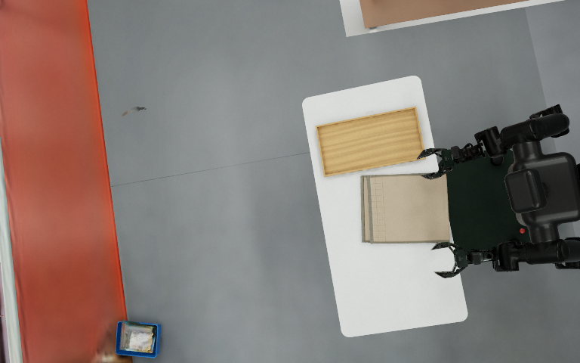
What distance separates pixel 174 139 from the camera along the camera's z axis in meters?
3.728

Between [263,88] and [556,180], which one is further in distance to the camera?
[263,88]

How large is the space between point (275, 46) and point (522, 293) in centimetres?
219.7

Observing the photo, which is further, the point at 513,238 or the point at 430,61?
the point at 430,61

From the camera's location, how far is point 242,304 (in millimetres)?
3545

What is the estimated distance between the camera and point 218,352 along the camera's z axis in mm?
3547

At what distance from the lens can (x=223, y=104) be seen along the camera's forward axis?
3686 millimetres

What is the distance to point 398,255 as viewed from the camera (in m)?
2.624

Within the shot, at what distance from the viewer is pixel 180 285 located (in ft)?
11.915

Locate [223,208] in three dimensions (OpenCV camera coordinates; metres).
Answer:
(-0.439, 0.178, 3.623)

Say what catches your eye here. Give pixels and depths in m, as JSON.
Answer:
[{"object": "wooden tray", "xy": [366, 146], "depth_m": 2.691}, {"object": "beige towel", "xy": [416, 221], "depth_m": 2.618}]

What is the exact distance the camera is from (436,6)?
3483mm

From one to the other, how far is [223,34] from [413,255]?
2.048 m

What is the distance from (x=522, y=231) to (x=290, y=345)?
1.562 meters

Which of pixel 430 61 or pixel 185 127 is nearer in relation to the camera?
pixel 430 61

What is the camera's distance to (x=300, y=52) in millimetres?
3621

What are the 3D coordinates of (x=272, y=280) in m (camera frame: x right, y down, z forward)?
(-0.115, 0.636, 3.525)

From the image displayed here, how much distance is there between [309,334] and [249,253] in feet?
2.095
